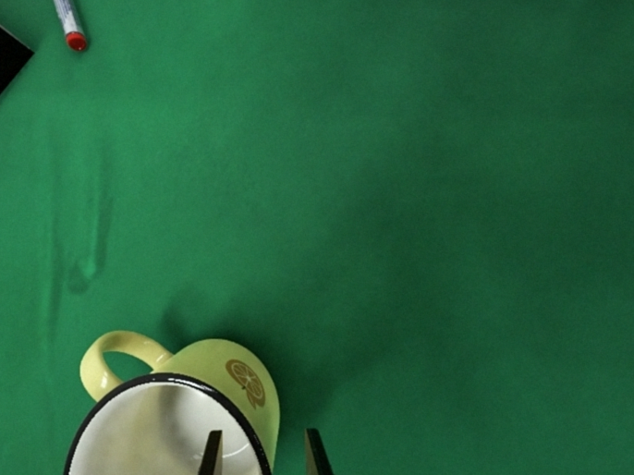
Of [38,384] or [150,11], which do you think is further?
[150,11]

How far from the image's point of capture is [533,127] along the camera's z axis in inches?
9.03

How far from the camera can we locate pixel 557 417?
0.219 metres

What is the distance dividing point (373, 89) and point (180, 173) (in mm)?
169

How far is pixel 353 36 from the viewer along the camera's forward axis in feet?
0.748

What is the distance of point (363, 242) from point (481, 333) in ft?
0.296

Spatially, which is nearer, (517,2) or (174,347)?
(174,347)

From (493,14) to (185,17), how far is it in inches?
9.99

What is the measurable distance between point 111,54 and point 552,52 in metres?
0.360

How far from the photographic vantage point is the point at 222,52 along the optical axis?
22.2 cm

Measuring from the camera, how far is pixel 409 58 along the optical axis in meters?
0.229

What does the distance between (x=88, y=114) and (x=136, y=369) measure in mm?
227

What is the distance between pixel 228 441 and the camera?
200 mm

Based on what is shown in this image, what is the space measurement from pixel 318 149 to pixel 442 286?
0.421 ft

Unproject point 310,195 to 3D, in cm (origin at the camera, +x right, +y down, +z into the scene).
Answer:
(-1.0, -3.5, 21.9)

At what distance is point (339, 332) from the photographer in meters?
0.215

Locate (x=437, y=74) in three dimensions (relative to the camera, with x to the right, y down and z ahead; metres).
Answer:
(0.084, -0.127, 0.229)

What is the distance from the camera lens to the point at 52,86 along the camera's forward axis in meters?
0.212

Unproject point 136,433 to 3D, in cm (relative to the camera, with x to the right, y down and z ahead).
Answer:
(-11.1, 11.5, 16.4)

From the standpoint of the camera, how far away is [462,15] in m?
0.232
